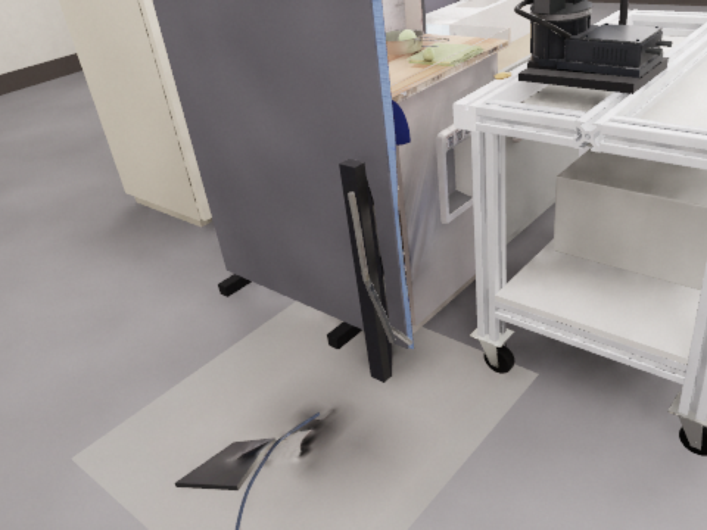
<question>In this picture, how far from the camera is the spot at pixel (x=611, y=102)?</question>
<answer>0.92 meters.</answer>
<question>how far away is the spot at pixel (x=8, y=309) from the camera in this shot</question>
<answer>1.67 meters.</answer>
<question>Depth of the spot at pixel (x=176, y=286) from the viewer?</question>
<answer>1.66 meters.</answer>
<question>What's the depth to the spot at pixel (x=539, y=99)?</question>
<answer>1.08 meters.</answer>
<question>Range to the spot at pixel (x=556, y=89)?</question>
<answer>1.11 meters.</answer>
